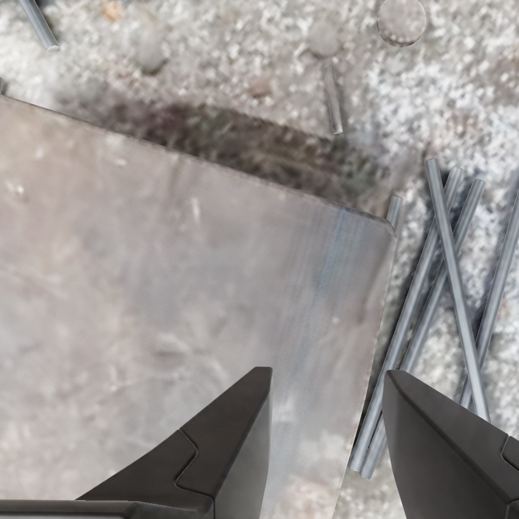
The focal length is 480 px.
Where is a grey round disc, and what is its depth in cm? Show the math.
Position in the image: (405, 14)
Edge pixels: (376, 23), (426, 23)
Apparent size = 426 − 376 = 50 px
True size ≈ 2.4 cm
Distance from the camera = focal length × true size ÷ apparent size = 480 × 2.4 ÷ 50 = 23.0 cm
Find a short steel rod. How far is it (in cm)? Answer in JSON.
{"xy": [484, 342], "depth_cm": 22.7}
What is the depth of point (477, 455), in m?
0.07
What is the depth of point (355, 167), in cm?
23.5
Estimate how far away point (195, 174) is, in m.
0.15
